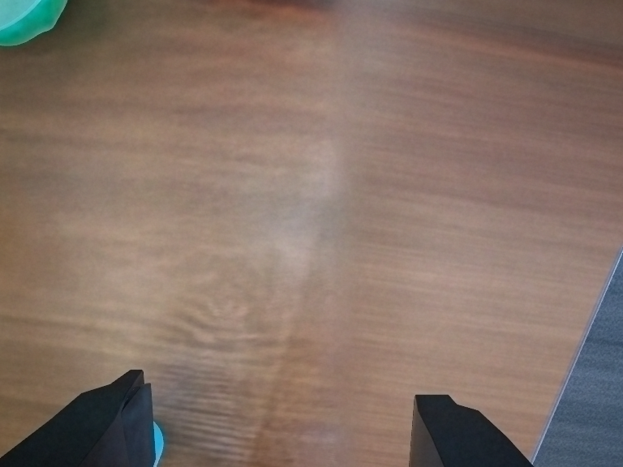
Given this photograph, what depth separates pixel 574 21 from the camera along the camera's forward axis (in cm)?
12.0

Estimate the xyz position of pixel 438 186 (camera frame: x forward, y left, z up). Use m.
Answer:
(0.135, -0.047, 0.018)

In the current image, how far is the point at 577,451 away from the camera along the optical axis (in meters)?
1.13

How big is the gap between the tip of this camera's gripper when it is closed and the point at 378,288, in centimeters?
7.8

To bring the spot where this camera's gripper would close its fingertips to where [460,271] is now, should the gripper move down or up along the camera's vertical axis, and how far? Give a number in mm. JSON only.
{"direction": "up", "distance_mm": 24}

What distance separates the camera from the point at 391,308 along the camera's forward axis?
0.484 ft

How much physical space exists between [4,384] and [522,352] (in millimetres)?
223

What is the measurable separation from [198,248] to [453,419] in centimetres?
10.7

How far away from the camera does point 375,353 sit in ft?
0.50

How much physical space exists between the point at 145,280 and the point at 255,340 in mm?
51

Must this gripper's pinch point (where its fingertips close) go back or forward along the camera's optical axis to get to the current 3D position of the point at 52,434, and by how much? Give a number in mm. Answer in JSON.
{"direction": "back", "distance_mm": 20}

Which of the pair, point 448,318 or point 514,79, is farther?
point 448,318

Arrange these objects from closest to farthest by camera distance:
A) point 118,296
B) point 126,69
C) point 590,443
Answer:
1. point 126,69
2. point 118,296
3. point 590,443

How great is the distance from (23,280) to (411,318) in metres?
0.16

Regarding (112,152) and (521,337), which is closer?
(112,152)

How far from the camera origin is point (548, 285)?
145mm

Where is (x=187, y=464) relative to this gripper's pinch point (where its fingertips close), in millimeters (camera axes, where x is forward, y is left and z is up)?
(91, 51, -69)

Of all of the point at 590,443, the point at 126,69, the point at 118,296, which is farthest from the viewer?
the point at 590,443

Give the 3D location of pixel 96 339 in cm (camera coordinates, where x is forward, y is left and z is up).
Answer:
(15.0, 9.0, -4.4)

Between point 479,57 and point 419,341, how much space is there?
110 millimetres

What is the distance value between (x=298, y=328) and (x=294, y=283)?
20 millimetres

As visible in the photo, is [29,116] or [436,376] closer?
[29,116]

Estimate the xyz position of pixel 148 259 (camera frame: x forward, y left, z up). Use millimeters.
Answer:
(141, 64, -10)

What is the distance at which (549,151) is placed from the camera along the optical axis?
132 millimetres

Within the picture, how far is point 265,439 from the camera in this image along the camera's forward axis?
16.4 cm

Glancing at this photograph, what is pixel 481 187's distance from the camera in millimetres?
135

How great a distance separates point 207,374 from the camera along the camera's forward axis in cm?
15.5
